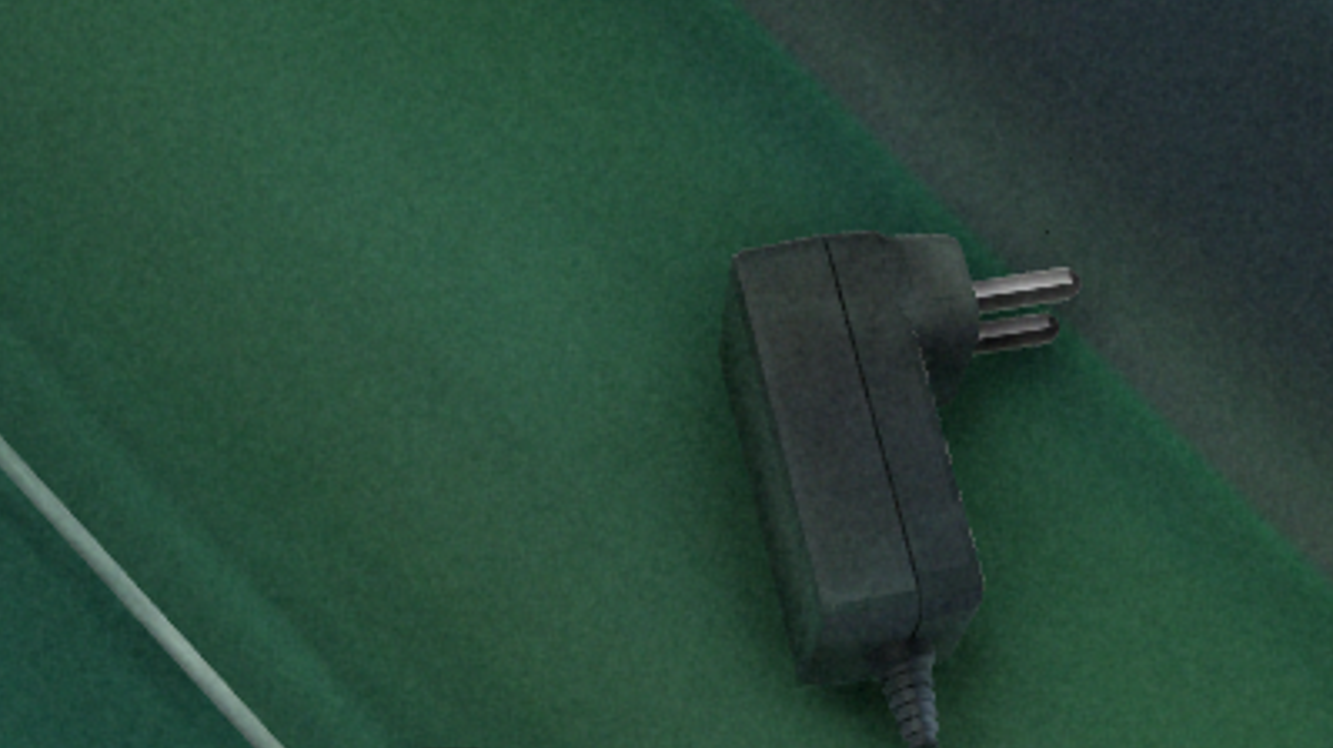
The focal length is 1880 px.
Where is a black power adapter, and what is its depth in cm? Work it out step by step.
Location: (793, 352)
Edges: (788, 650), (918, 234)
Size in pixels = sqrt((918 - 788)**2 + (650 - 234)**2) = 436 px
Real size ~ 6.5 cm
Distance = focal length * real size / size in pixels = 1880 * 6.5 / 436 = 28.0 cm
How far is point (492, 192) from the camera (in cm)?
31.3
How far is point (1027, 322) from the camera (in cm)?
30.2
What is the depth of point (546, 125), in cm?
31.8
